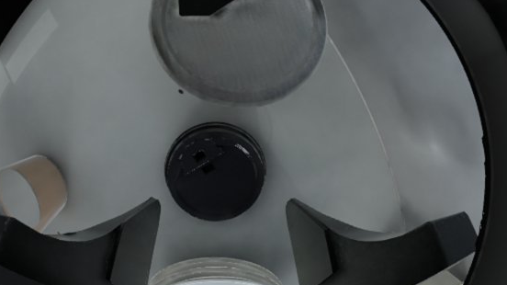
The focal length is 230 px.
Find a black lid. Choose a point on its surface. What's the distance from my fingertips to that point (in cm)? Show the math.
Where the fingertips would meet: pixel (221, 198), depth: about 14.3 cm
Black lid: pixel (208, 181), depth: about 18.6 cm
Forward = object depth - fingertip depth = 18.6 - 14.3 = 4.3 cm
Right of the fingertips: about -1.2 cm
Down from the fingertips: about -0.6 cm
Total distance = sqrt(forward^2 + right^2 + down^2) = sqrt(4.3^2 + (-1.2)^2 + (-0.6)^2) = 4.5 cm
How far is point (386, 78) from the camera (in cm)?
13.3
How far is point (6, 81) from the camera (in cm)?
15.9
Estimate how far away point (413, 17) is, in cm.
7.3
